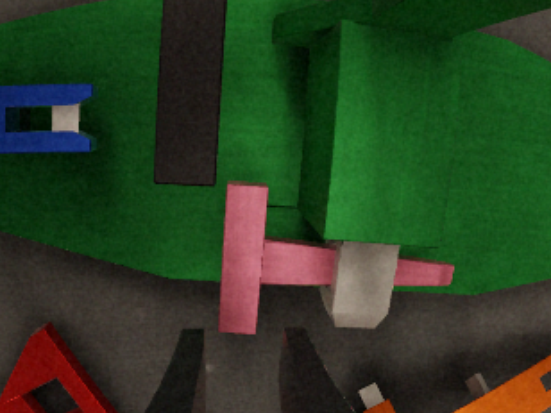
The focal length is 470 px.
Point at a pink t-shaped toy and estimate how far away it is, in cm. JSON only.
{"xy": [253, 249], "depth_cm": 13.6}
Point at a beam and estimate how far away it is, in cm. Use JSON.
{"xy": [514, 394], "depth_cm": 16.6}
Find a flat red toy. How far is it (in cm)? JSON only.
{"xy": [45, 347], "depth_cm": 17.7}
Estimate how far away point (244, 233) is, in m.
0.135
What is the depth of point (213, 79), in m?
0.055
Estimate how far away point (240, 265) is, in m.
0.138
